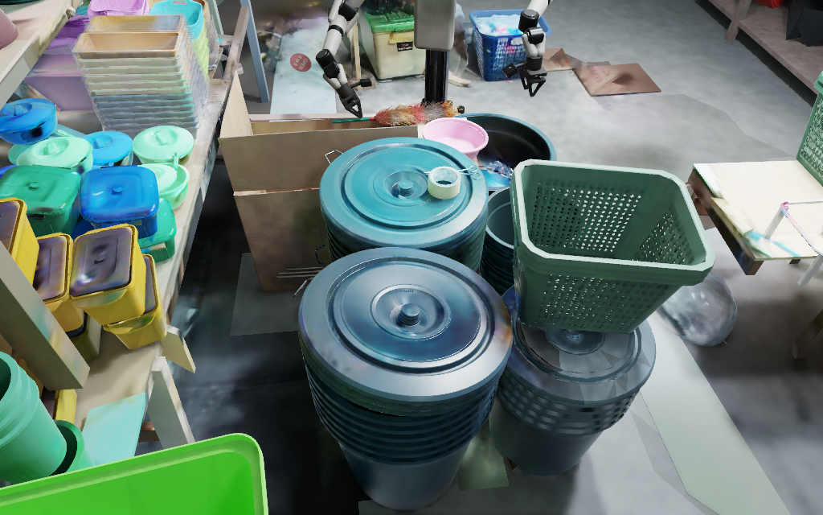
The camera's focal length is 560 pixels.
Does a 0.2 metres opening suffice to grasp the pale yellow tape roll across its width?
[a] No [b] Yes
[b]
Quick check: width of the slate lidded bin at (439,368)?
[a] 0.49 metres [b] 1.05 metres
[a]
Estimate depth: the stacked baskets at (125,82).
[a] 1.79 metres [b] 2.67 metres
[a]
what depth is the pale yellow tape roll at
[a] 1.61 metres [b] 0.74 metres
[a]
